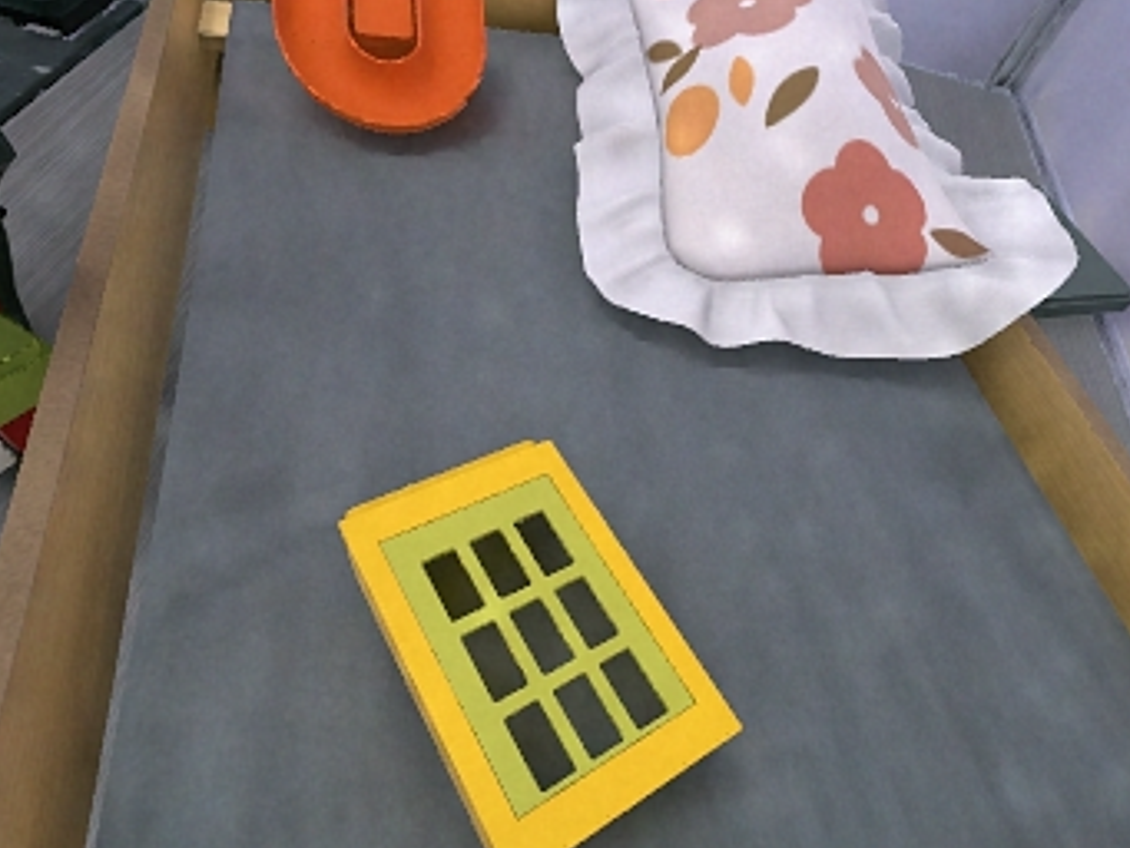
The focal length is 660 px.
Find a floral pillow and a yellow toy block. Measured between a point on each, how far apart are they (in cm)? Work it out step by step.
Floral pillow: at (694, 157), depth ≈ 29.3 cm
Yellow toy block: at (468, 511), depth ≈ 17.9 cm
Gap across the image ≈ 17.1 cm
Depth gap = 29.3 − 17.9 = 11.4 cm
Total distance = √(gap across the image² + depth gap²) = √(17.1² + 11.4²) = 20.6 cm
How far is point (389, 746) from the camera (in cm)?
17.8
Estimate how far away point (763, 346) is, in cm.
29.4
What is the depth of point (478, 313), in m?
0.27
